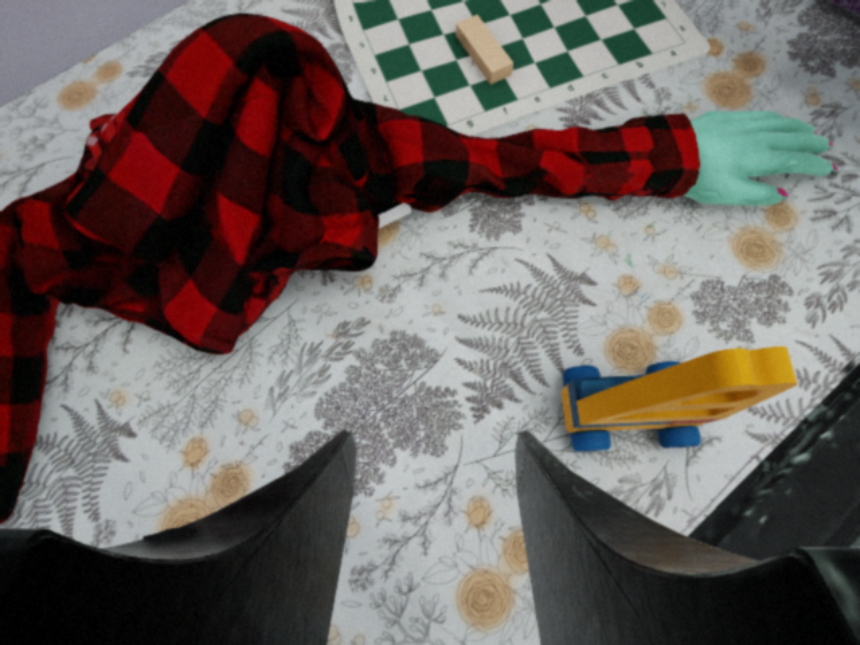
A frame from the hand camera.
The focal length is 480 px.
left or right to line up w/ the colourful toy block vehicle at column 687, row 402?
Right, as far as I can tell.
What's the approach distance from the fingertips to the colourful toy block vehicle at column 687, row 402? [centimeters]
Approximately 7.3cm.
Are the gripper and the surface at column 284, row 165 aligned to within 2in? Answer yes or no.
No.
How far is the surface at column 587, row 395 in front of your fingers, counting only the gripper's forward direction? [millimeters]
118mm in the pointing direction.
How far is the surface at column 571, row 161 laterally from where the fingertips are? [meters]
Estimate: 0.106m to the right.
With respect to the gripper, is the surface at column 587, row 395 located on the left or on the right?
That's right.
